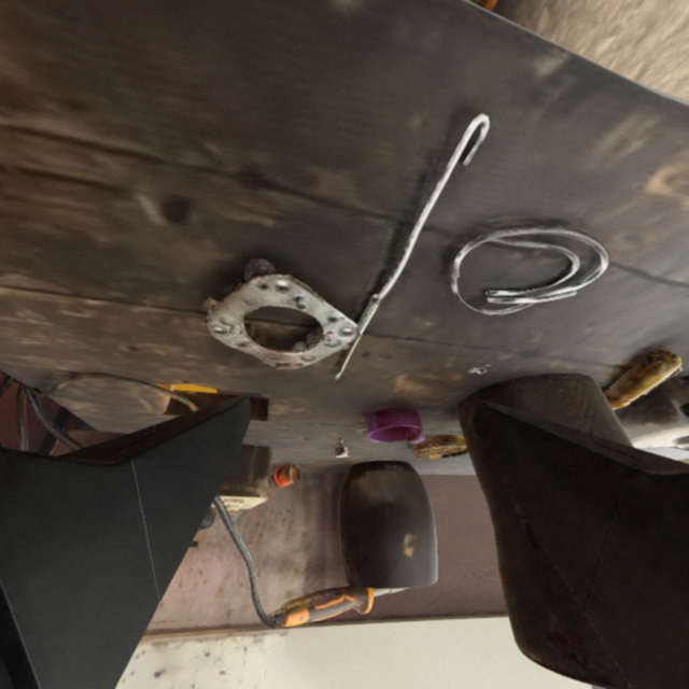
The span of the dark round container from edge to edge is 14.6 cm.
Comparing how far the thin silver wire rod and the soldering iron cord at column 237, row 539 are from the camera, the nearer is the thin silver wire rod.
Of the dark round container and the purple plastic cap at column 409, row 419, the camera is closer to the purple plastic cap.
